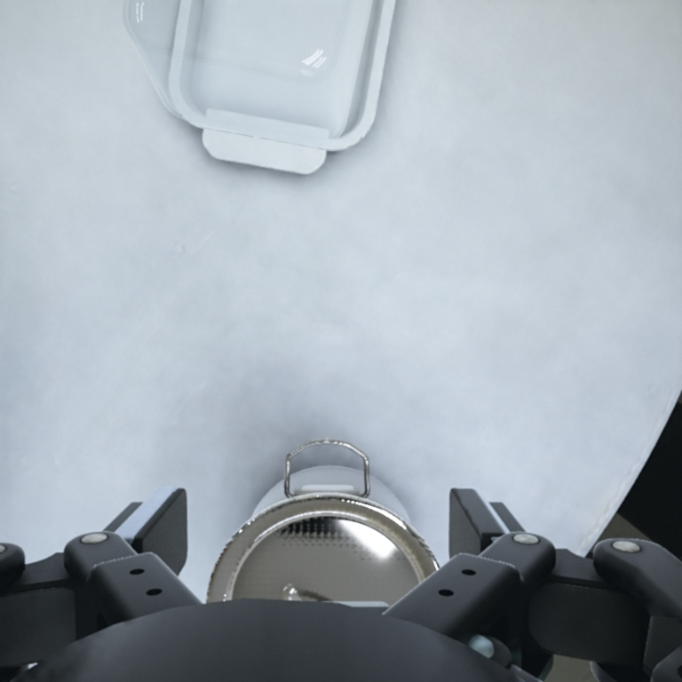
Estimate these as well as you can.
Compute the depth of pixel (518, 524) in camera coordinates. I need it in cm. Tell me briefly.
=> 15.4 centimeters or so.
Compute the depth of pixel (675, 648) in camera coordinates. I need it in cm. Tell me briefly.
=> 9.1 centimeters or so.
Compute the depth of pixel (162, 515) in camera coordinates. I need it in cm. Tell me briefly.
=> 15.5 centimeters or so.
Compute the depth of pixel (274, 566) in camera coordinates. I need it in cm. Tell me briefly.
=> 25.4 centimeters or so.
